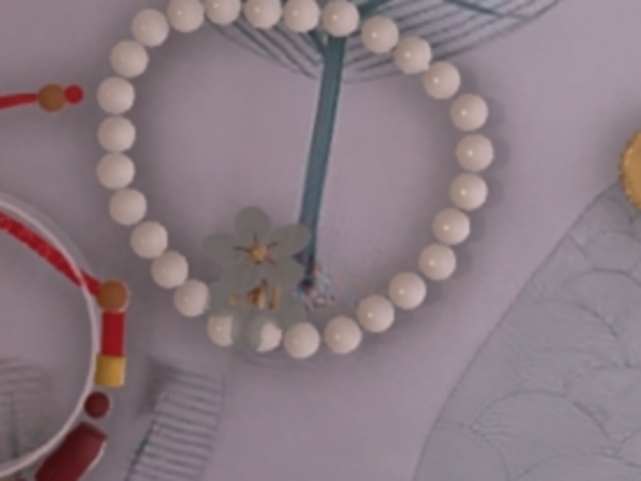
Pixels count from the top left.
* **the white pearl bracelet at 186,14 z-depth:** 255 mm
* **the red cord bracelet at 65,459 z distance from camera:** 263 mm
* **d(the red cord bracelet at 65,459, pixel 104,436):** 8 mm
